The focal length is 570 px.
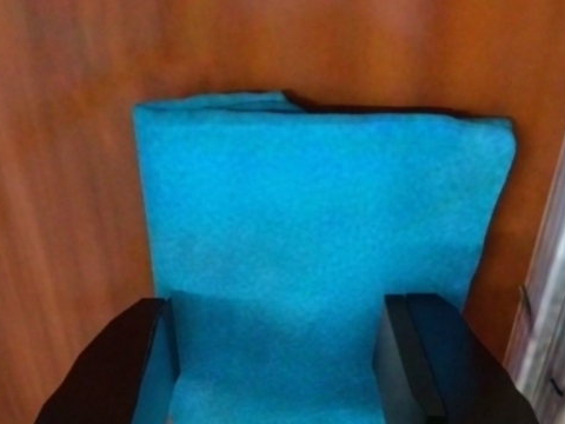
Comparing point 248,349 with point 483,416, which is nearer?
point 483,416

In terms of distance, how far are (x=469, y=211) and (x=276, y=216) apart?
40 mm

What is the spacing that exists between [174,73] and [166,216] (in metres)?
0.030

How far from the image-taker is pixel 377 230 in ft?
0.400

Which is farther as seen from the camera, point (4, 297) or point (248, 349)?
point (4, 297)

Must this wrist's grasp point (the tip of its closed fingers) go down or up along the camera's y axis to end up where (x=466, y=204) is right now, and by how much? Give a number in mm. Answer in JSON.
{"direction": "up", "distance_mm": 29}

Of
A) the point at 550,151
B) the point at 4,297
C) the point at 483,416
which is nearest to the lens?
the point at 483,416

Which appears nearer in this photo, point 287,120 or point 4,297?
point 287,120

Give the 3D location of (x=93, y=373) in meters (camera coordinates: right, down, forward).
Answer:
(-0.035, 0.030, 0.105)

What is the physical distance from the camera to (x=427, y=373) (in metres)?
0.108

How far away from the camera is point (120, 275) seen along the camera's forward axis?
0.500ft

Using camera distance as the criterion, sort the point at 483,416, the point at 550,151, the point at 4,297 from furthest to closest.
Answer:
the point at 4,297 → the point at 550,151 → the point at 483,416

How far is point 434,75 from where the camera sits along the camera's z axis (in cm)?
11.5

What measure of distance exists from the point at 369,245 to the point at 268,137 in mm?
33

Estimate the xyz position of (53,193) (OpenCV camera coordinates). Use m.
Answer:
(-0.057, -0.005, 0.142)

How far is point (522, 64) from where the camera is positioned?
112mm

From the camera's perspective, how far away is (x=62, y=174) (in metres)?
0.138

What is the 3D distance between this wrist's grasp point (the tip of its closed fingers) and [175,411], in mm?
41

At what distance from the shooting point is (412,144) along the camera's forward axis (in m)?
0.113

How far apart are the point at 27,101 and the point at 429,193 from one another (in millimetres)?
92

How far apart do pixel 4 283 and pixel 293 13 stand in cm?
11.0

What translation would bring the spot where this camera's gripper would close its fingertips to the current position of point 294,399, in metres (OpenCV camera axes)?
(0.005, 0.021, 0.010)

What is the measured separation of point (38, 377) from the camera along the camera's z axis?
0.178m

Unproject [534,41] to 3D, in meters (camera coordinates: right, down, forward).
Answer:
(0.048, -0.032, 0.110)

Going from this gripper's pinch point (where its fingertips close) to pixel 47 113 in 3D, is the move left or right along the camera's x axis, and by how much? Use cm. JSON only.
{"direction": "left", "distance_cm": 5.2}

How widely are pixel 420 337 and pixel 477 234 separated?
0.025m

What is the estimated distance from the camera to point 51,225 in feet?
0.482
